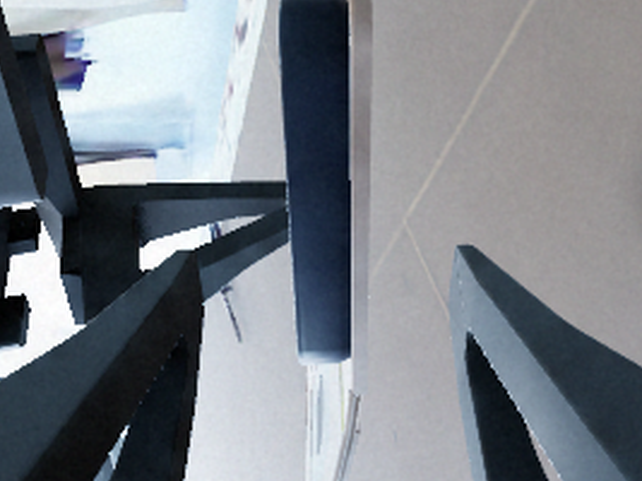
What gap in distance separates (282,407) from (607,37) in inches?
32.84

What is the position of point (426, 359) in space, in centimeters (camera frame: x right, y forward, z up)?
(9.7, 61.8, -10.7)

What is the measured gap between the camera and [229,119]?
1.127 meters

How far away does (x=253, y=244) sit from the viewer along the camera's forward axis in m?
0.189

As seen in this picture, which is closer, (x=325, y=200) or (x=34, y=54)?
(x=325, y=200)

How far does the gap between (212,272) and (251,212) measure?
0.033 m

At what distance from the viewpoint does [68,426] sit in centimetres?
6.5

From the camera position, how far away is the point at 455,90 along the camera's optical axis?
51.0 cm

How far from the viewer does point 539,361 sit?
73 millimetres

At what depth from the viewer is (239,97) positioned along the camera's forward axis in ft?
3.466

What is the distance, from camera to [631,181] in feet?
1.206

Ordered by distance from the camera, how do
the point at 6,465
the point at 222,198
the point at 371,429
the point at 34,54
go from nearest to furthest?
the point at 6,465, the point at 34,54, the point at 222,198, the point at 371,429

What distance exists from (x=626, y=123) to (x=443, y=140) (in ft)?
0.612

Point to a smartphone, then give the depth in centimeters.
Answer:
(323, 188), 11.8 centimeters

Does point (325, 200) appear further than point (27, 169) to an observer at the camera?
No

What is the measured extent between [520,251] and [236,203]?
306 mm

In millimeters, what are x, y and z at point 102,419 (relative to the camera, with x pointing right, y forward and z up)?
(-23, 73, -19)

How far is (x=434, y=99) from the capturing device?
541 millimetres
